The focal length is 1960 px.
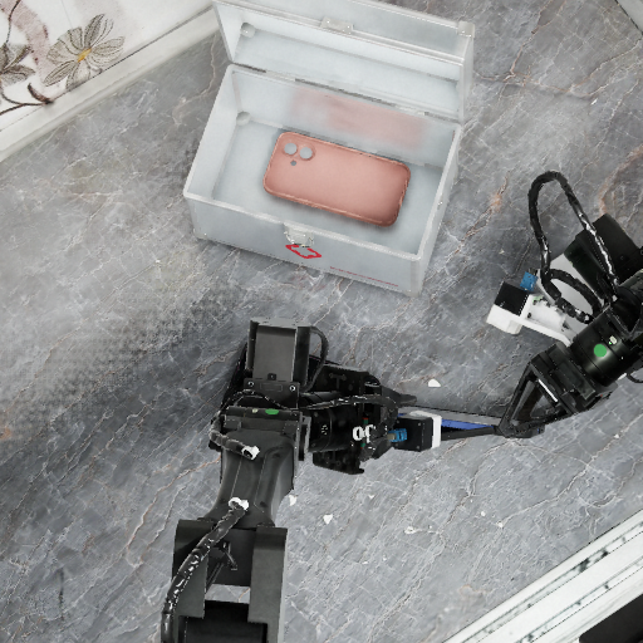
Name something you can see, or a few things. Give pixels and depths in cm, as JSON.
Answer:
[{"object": "pink phone case", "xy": [371, 186], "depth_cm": 211.7}, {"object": "light grey case", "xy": [308, 37], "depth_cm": 202.8}]

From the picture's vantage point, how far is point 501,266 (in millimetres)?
2089

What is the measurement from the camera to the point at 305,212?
6.930 feet

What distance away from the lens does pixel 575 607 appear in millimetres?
1971

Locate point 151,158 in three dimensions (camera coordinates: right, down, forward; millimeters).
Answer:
(-186, -178, 2147)

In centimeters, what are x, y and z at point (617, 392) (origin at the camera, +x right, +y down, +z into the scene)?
(30.7, 7.4, 203.7)

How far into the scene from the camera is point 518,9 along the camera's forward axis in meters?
2.190

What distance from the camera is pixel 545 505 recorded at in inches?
78.76

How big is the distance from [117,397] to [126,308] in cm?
9.9

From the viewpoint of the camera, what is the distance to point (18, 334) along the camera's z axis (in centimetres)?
208.5

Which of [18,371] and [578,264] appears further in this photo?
[18,371]

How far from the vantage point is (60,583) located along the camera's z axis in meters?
1.994

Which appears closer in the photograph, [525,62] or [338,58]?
[338,58]

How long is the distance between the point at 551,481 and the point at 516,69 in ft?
1.538

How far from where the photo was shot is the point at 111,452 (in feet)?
6.685

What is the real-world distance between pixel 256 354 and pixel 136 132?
0.438 meters

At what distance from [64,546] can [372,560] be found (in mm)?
315
